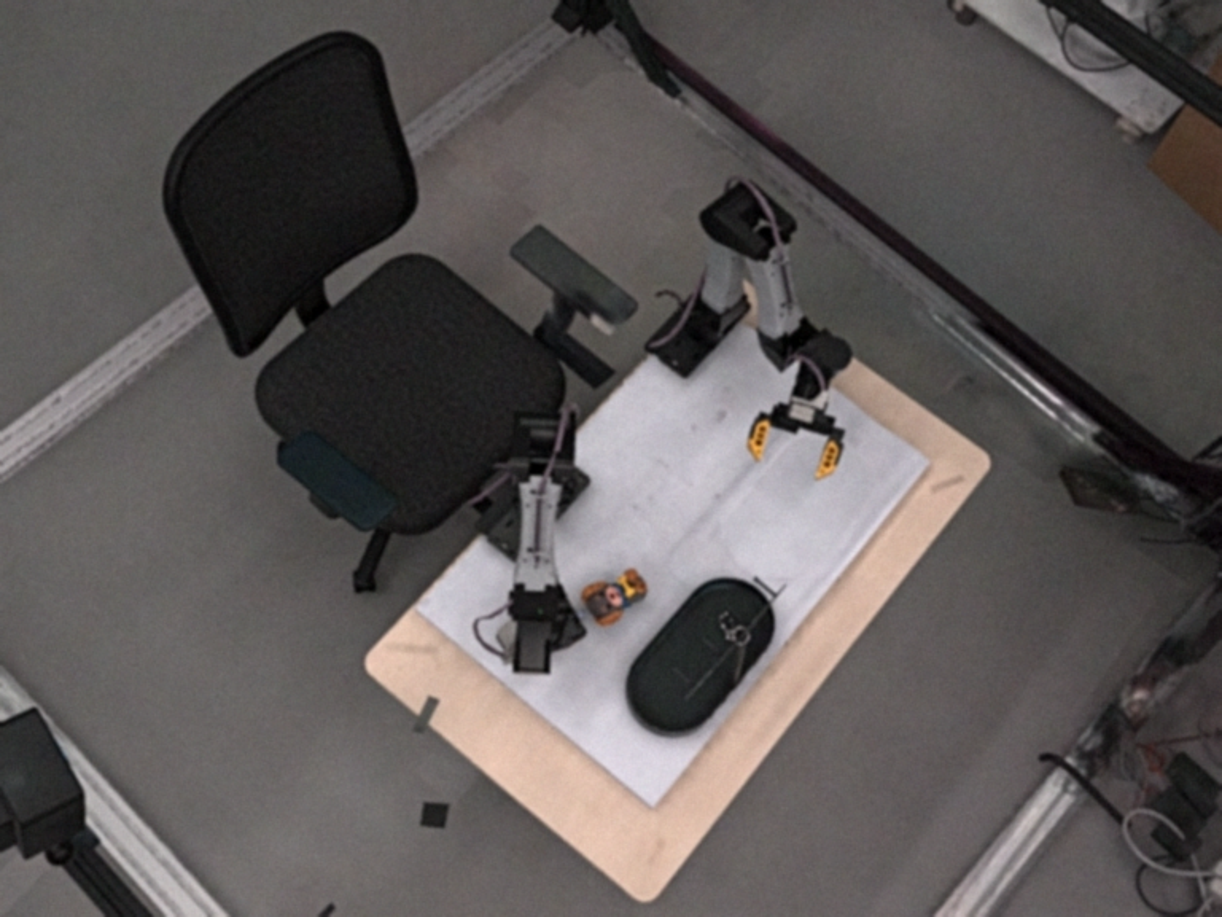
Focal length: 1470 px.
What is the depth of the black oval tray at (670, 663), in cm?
239.8
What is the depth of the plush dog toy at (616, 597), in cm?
236.6
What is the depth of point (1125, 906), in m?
2.905
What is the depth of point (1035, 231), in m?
3.580
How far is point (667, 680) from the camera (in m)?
2.375
